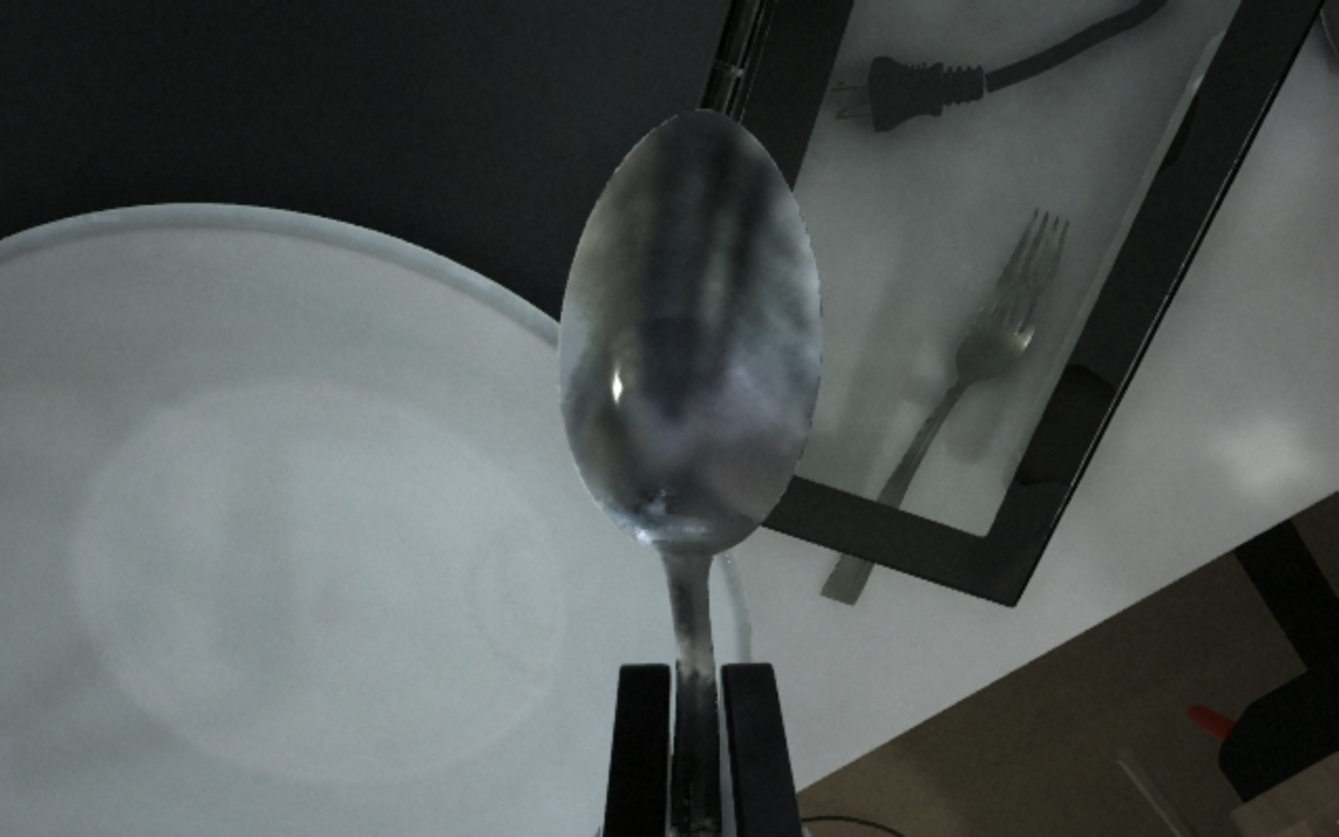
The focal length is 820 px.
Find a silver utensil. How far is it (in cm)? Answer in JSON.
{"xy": [701, 340], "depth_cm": 10.5}
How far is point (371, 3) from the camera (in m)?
0.131
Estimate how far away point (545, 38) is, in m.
0.134
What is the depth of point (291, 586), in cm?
16.3
